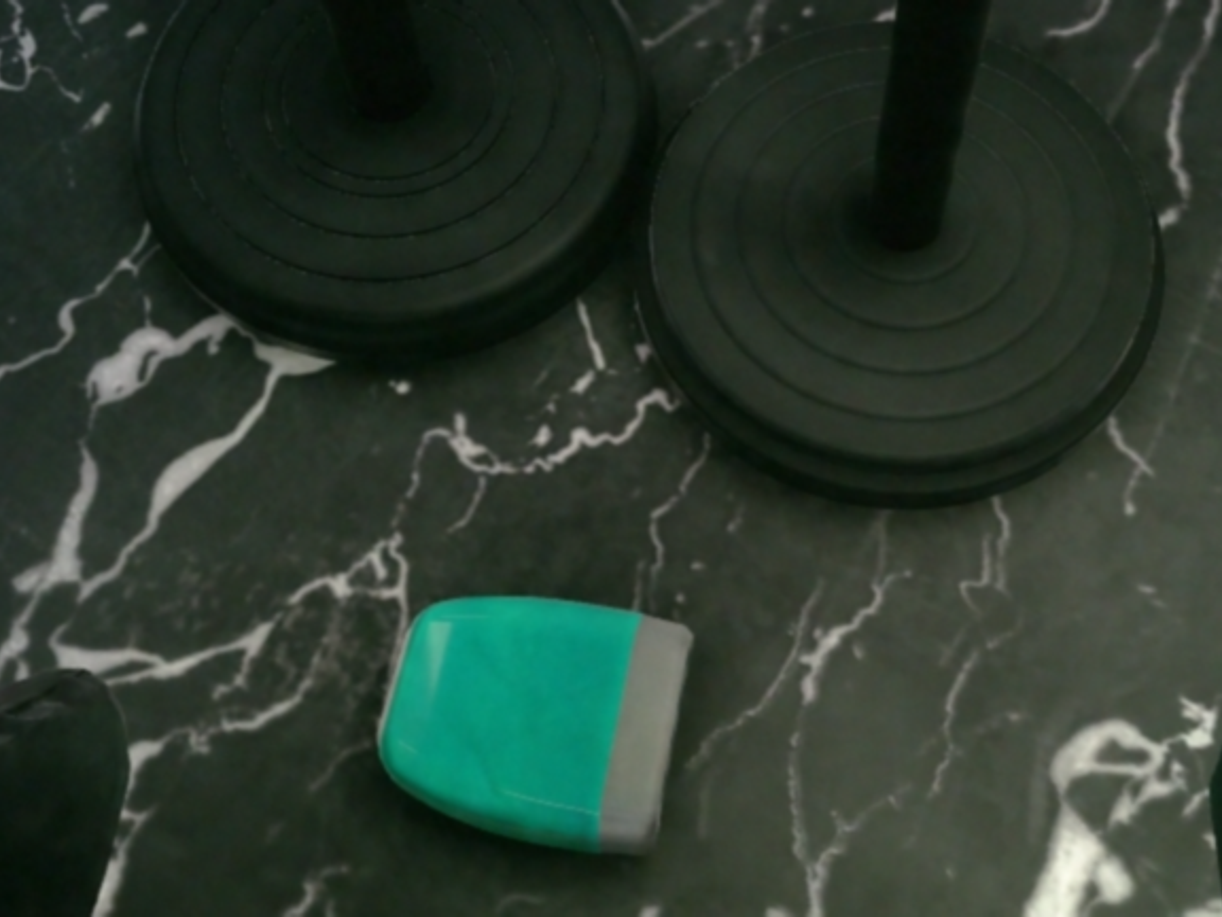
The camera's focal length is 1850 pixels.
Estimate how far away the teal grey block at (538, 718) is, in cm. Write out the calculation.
True span: about 5.4 cm
Edge pixels: (388, 691), (672, 743)
Apparent span = sqrt((672 - 388)^2 + (743 - 691)^2) = 289 px
Distance from the camera = focal length * true span / apparent span = 1850 * 5.4 / 289 = 34.6 cm
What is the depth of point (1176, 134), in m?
0.42
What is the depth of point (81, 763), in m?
0.14
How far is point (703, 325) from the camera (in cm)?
37.5
